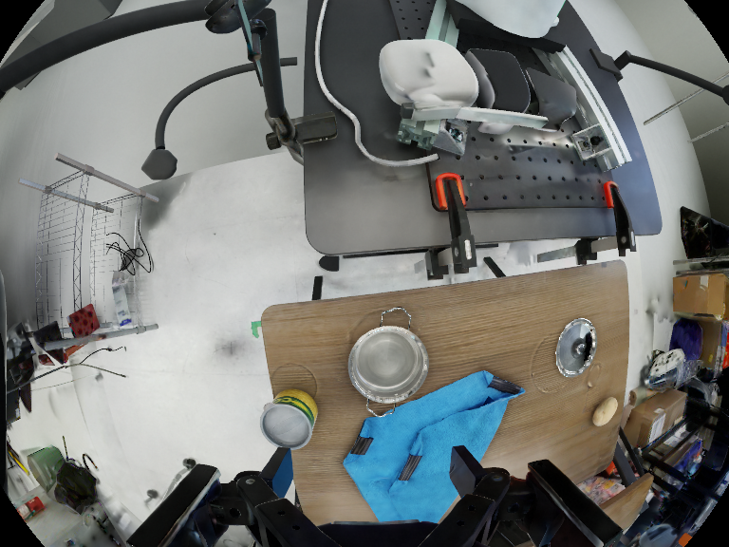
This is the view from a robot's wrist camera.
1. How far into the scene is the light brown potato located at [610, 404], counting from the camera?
About 34.3 centimetres from the camera.
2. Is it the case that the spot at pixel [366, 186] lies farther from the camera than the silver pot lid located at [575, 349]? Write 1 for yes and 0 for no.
0
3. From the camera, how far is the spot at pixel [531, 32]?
24.3 centimetres from the camera.
